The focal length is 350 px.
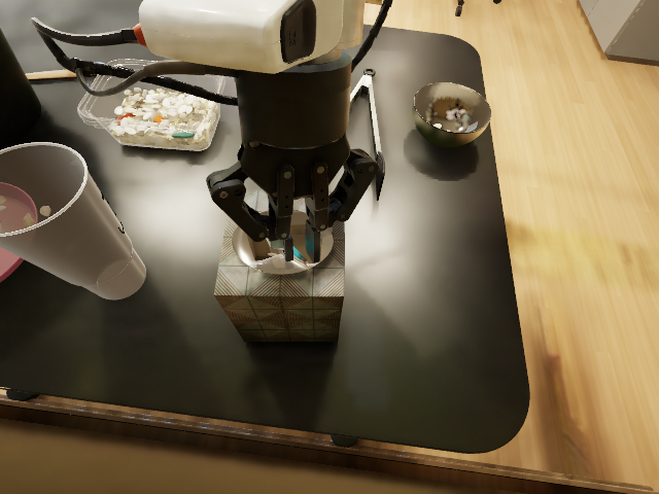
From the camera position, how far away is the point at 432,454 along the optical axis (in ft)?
3.14

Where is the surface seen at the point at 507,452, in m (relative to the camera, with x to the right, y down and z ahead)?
(0.495, 0.572, 0.963)

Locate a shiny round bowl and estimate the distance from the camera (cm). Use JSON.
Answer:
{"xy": [473, 115], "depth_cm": 57.9}

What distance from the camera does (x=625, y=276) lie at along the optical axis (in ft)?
4.14

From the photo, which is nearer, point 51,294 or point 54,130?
point 51,294

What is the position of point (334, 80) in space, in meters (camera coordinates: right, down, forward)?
(0.003, -0.098, 0.207)

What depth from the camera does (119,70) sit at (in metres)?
0.31

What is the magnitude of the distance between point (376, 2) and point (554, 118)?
4.589 ft

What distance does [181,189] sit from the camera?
0.52m

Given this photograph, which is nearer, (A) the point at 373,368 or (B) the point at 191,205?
(A) the point at 373,368

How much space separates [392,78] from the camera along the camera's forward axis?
0.67m

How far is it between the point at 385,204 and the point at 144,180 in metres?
0.35

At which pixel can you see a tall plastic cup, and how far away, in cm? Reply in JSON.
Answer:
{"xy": [63, 230], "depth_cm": 29.3}

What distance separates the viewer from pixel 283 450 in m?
0.96

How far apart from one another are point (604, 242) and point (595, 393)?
61.0 centimetres

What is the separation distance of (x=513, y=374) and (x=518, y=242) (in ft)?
3.54

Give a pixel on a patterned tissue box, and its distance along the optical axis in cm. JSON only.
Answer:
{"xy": [304, 315], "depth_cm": 33.5}

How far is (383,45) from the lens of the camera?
2.400 ft

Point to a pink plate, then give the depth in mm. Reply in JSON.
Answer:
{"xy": [11, 261], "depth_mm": 448}

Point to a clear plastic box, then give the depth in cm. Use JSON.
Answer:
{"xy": [188, 138], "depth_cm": 52.5}

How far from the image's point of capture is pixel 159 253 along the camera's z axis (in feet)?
1.52
